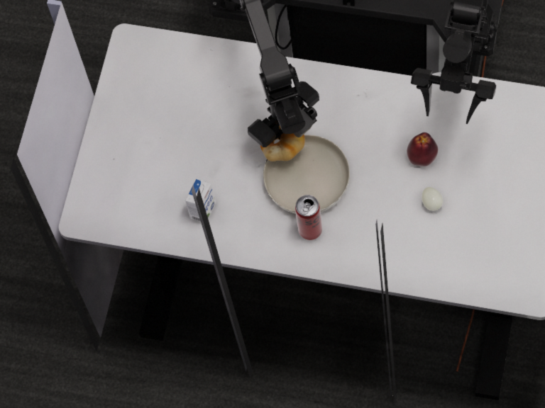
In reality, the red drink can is 0.06 m wide.
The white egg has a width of 0.05 m.
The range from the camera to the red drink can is 4.32 m.
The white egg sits 4.41 m from the camera.
